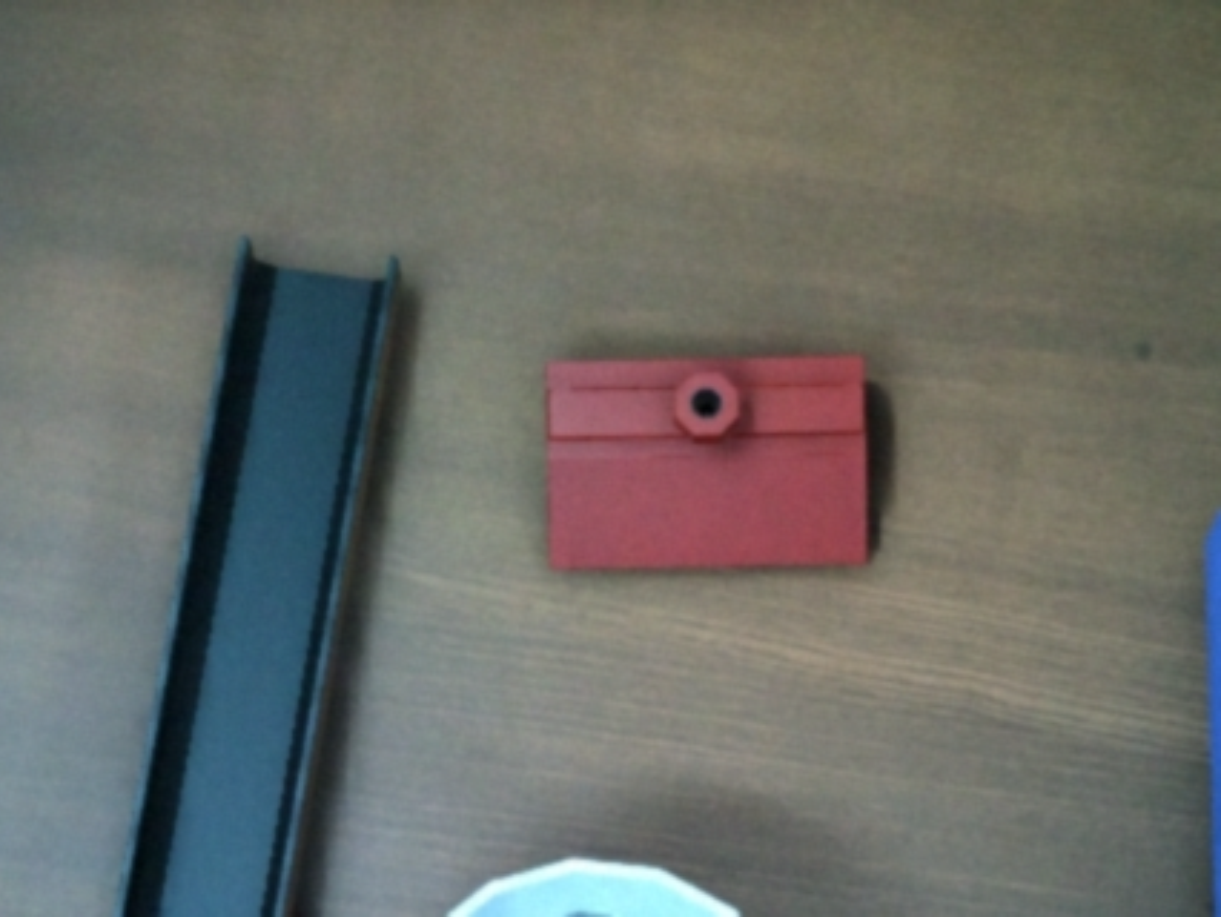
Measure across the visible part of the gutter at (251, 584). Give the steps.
True size ≈ 5.9 cm
Opposite edges: (177, 571), (346, 602)
Apparent size = √((346 − 177)² + (602 − 571)²) = 172 px
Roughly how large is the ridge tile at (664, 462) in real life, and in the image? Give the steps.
True size ≈ 10.9 cm
Opposite edges: (547, 465), (865, 459)
Apparent size = √((865 − 547)² + (465 − 459)²) = 318 px
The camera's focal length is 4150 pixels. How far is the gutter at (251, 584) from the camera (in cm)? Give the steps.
Distance = focal length × true size ÷ apparent size = 4150 × 5.9 ÷ 172 = 142.4 cm
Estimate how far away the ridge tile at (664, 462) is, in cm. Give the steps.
Distance = focal length × true size ÷ apparent size = 4150 × 10.9 ÷ 318 = 142.2 cm
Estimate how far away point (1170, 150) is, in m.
1.485
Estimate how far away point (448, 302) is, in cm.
147.8
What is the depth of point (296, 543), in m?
1.449
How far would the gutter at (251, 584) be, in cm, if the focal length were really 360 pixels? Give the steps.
Distance = focal length × true size ÷ apparent size = 360 × 5.9 ÷ 172 = 12.3 cm
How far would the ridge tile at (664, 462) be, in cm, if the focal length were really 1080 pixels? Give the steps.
Distance = focal length × true size ÷ apparent size = 1080 × 10.9 ÷ 318 = 37.0 cm
